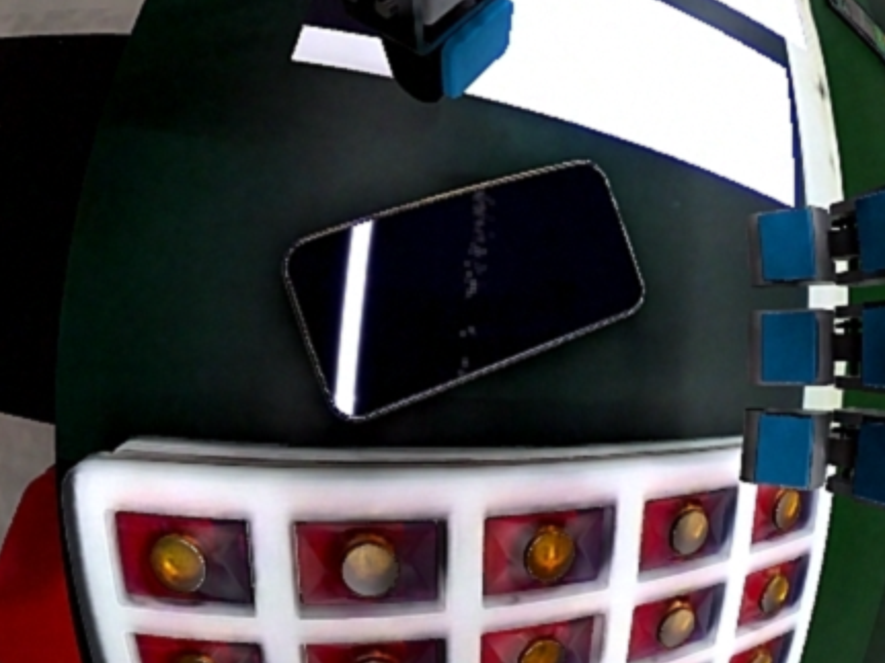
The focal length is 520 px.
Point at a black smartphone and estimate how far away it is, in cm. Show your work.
Position in the image: (479, 294)
Endpoints: (435, 197), (493, 369)
Size in pixels = sqrt((493 - 435)^2 + (369 - 197)^2) = 182 px
Physical size: about 7.7 cm
Distance from the camera = focal length * physical size / size in pixels = 520 * 7.7 / 182 = 22.0 cm
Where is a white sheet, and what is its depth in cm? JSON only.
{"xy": [631, 64], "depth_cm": 25.9}
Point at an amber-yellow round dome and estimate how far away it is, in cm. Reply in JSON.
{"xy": [159, 567], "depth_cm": 14.1}
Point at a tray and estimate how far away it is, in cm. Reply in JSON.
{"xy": [617, 448], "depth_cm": 23.8}
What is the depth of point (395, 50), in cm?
9.8
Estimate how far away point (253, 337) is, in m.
0.20
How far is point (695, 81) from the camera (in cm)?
27.4
